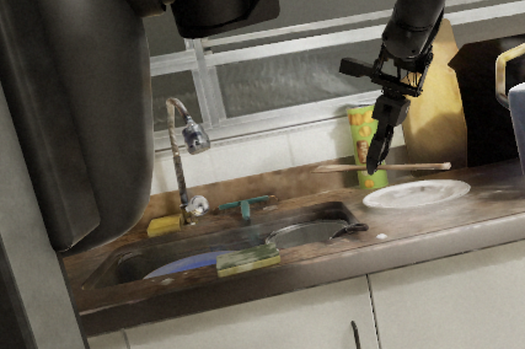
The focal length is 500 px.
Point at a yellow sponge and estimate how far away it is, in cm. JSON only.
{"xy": [176, 220], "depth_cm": 121.7}
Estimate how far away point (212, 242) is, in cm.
121.0
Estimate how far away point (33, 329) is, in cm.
34.7
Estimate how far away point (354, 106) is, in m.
1.296
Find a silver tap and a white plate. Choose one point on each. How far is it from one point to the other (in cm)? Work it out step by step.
Silver tap: pixel (187, 219), depth ≈ 124.1 cm
White plate: pixel (438, 192), depth ≈ 109.5 cm
Gap in the image plane ≈ 59.6 cm
Depth gap = 124.1 - 109.5 = 14.6 cm
Total distance = sqrt(gap in the image plane^2 + depth gap^2) = sqrt(59.6^2 + 14.6^2) = 61.4 cm
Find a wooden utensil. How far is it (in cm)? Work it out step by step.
Position in the image: (380, 166)
Edge pixels: (376, 168), (451, 165)
Size in the image = sqrt((451 - 376)^2 + (168 - 165)^2) = 75 px
True size ≈ 15.9 cm
Distance from the camera = focal length * true size / size in the image = 500 * 15.9 / 75 = 106.0 cm
